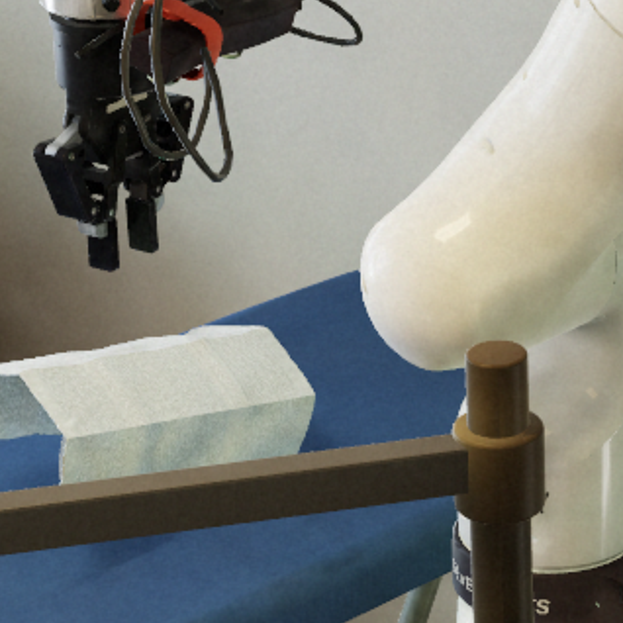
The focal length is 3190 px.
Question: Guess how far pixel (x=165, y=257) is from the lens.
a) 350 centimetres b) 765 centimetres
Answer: a)

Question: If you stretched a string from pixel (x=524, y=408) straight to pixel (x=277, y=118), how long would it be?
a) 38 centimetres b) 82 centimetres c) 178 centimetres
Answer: c)

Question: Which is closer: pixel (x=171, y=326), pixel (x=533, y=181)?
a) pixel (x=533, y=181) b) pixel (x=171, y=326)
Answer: a)

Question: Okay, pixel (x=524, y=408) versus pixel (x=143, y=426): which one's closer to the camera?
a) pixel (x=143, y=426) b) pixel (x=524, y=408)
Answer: b)

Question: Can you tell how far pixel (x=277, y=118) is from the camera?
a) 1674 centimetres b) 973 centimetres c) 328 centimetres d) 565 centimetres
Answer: c)

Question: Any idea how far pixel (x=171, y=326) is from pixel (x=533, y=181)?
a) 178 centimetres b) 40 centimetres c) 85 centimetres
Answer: a)

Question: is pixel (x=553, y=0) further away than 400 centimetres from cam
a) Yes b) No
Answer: b)

